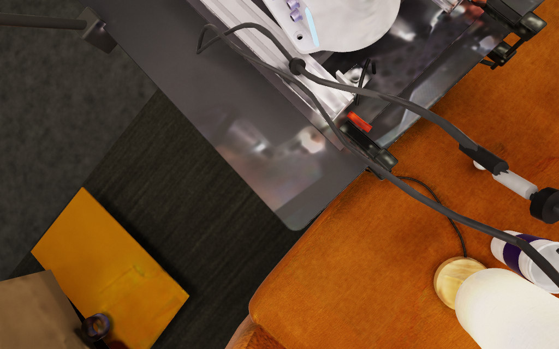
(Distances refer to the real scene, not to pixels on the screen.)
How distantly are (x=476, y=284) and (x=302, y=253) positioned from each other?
393 mm

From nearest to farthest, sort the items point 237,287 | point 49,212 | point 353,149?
point 353,149 < point 237,287 < point 49,212

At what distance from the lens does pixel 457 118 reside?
2.571ft

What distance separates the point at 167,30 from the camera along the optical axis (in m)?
0.593

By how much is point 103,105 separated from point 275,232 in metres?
0.926

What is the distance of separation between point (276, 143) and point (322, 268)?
0.419m

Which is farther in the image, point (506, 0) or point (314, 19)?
point (506, 0)

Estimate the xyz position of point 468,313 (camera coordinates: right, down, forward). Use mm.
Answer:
(324, 239, 577)

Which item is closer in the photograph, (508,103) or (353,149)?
(353,149)

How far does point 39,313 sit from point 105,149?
65.6 cm

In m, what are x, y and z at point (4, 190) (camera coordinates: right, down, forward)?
(-1.240, 0.070, 1.520)

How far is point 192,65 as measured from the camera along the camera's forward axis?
0.579 metres

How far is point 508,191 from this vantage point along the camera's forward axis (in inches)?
29.50

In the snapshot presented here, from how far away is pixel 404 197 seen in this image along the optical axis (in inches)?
31.20

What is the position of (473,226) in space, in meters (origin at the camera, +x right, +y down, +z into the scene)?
(0.124, 0.033, 0.216)

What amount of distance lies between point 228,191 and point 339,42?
0.954 metres

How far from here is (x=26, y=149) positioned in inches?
59.59

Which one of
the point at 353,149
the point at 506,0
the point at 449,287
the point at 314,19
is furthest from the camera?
the point at 449,287

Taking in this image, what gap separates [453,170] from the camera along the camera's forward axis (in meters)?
0.773

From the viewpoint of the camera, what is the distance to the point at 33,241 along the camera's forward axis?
147.5 centimetres

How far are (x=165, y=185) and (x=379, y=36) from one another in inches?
44.42

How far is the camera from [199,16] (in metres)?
0.584
